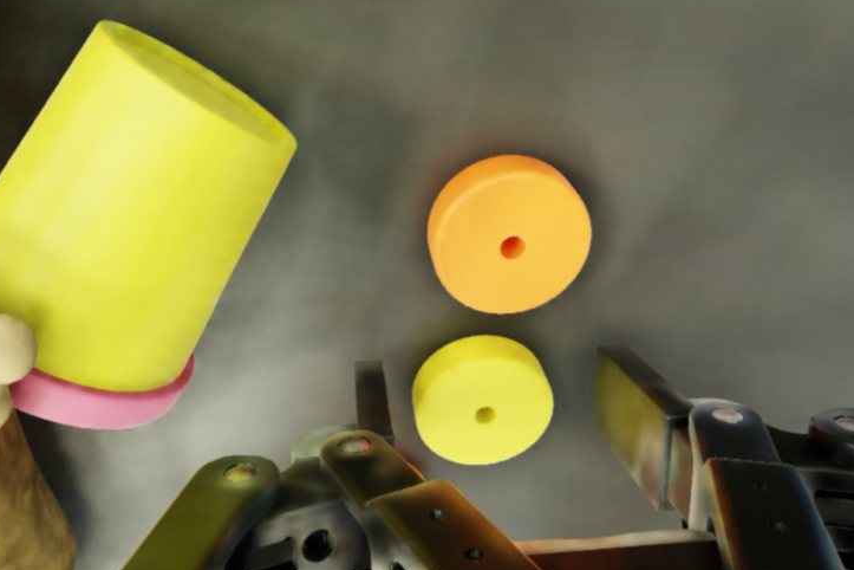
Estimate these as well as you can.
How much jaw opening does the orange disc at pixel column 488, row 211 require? 3.3 cm
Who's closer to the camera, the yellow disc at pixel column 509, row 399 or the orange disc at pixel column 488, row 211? The orange disc
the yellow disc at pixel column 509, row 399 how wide 3.3 cm
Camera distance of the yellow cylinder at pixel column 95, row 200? 10.7 cm
